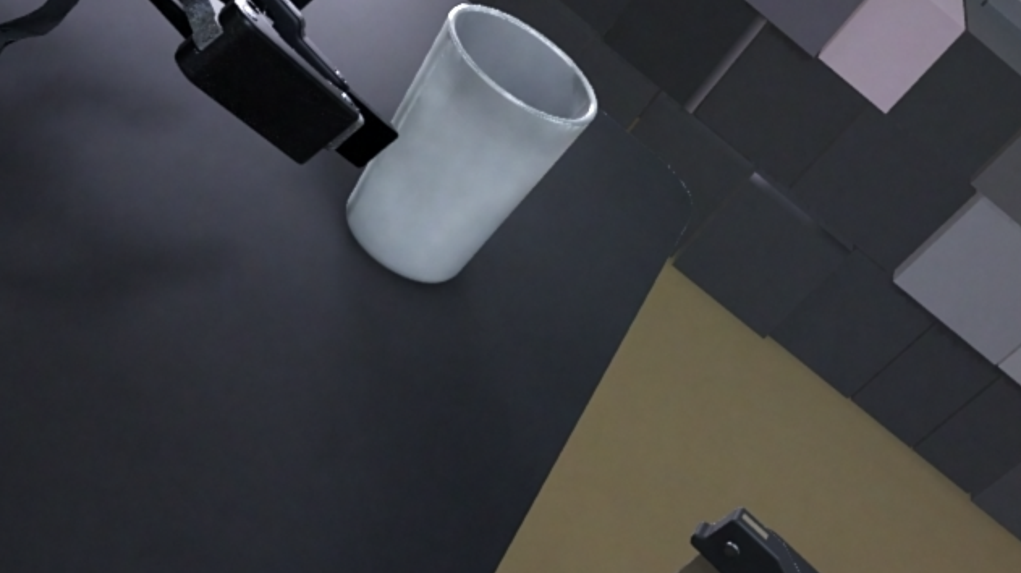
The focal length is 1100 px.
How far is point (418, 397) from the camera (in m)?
0.519
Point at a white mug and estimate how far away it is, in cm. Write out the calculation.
Pixel: (432, 224)
Edge pixels: (405, 278), (538, 34)
Span in the image = √((538 − 405)² + (278 − 34)²) = 278 px
Actual span ≈ 14.4 cm
Distance from the camera = focal length × actual span / span in the image = 1100 × 14.4 / 278 = 57.0 cm
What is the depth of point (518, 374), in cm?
57.6
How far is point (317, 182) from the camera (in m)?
0.586
